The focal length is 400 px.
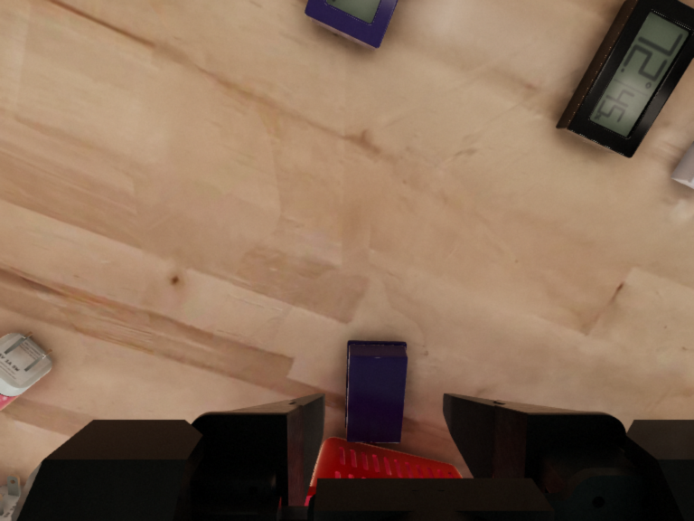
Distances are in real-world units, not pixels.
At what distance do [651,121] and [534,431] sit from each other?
142mm

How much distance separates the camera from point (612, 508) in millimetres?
97

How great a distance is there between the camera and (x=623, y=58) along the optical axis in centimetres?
16.1

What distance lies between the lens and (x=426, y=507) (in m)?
0.08

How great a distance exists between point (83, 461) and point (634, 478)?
0.430ft

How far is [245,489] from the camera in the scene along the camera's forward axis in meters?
0.11

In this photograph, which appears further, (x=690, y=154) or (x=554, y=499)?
(x=690, y=154)

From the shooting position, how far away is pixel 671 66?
0.16 m

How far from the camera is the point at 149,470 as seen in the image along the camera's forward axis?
91 mm

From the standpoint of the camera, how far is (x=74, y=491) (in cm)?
8.8

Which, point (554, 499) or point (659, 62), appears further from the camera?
point (659, 62)

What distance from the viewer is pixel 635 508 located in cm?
9.7

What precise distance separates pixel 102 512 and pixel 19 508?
0.02 meters

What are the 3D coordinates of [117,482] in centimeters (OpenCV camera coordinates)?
(-5.1, 5.0, 8.9)

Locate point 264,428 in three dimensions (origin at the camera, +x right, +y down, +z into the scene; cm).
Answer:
(-2.4, 4.8, 11.5)

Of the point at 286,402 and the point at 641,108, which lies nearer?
the point at 286,402
